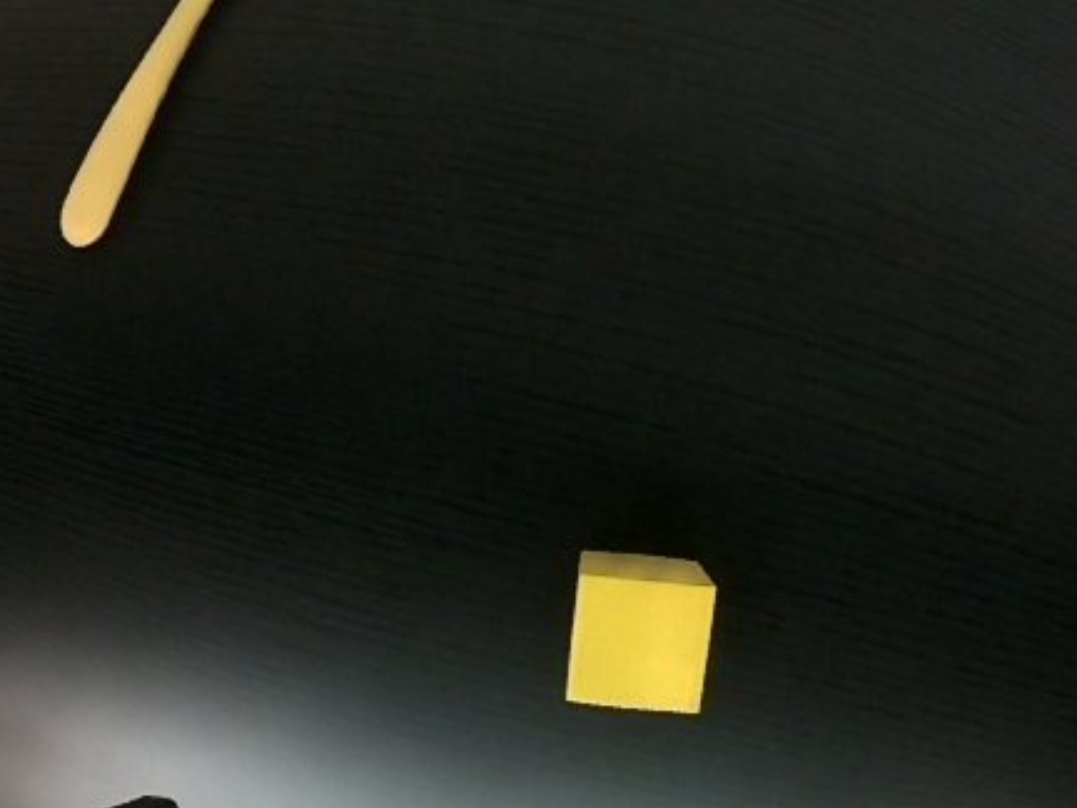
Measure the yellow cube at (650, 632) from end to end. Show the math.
True span ≈ 3.4 cm
Edge pixels: (573, 624), (710, 639)
Span in pixels = sqrt((710 - 573)^2 + (639 - 624)^2) = 138 px
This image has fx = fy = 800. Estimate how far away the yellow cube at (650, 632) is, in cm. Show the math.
Depth = focal length * true span / span in pixels = 800 * 3.4 / 138 = 19.7 cm
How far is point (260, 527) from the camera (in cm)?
22.8
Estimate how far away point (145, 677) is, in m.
0.23
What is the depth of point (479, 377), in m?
0.23
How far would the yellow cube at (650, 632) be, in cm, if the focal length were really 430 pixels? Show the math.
Depth = focal length * true span / span in pixels = 430 * 3.4 / 138 = 10.6 cm
